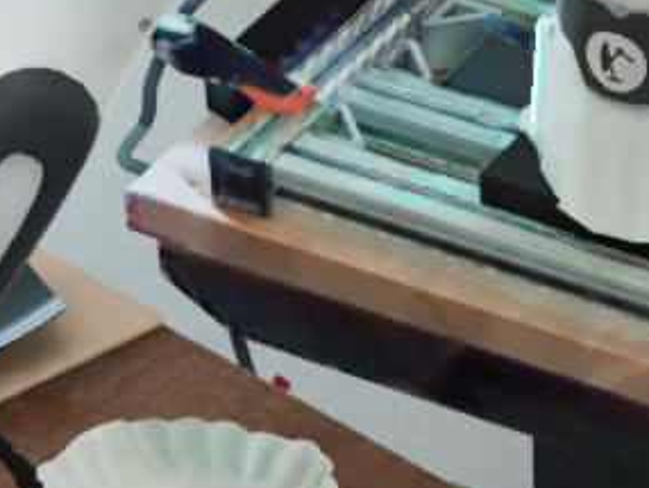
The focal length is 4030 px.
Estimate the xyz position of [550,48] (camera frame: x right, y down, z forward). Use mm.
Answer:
(125, -108, 2222)

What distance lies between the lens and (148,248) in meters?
3.652

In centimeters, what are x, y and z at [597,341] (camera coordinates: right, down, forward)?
(15.1, 5.4, 222.1)

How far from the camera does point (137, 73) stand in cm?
388.1

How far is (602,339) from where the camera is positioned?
7.292 ft

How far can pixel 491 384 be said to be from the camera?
228.9 centimetres

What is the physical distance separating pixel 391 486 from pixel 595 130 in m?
0.223

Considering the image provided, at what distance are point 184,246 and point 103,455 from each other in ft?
0.775

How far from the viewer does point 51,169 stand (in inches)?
67.24

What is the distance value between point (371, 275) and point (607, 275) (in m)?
0.150

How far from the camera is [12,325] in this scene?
89.28 inches

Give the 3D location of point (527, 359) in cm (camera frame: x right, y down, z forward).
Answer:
(11.4, 6.5, 225.2)

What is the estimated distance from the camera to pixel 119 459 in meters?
2.151

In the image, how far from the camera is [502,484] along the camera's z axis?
335.9cm

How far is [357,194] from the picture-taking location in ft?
7.470
